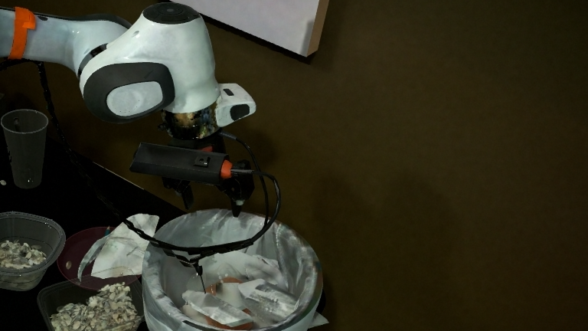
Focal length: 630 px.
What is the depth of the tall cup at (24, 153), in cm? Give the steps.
Actual span ~ 18.1 cm
Opposite edges: (24, 109), (24, 188)
Span in the image = 188 - 109 = 79 px
Distance = focal length * actual span / span in the image = 630 * 18.1 / 79 = 144.3 cm
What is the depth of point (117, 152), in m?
1.54
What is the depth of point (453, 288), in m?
1.22
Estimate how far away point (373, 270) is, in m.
1.30
